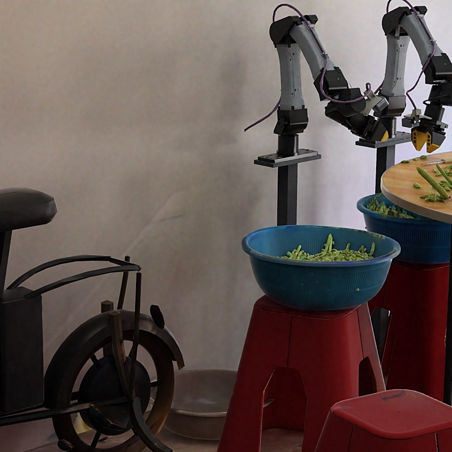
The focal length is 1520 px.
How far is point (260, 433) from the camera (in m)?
4.053
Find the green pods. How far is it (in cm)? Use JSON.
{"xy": [431, 198], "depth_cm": 402.3}
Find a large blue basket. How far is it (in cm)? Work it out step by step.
Pixel: (320, 282)
Edge pixels: (251, 267), (389, 267)
Span in the image = 389 - 251 = 138 px
True span ≈ 36.4 cm
Depth = focal length × true span / span in the image = 1520 × 36.4 / 138 = 400.9 cm
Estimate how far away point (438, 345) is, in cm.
448.9
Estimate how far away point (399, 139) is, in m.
4.863
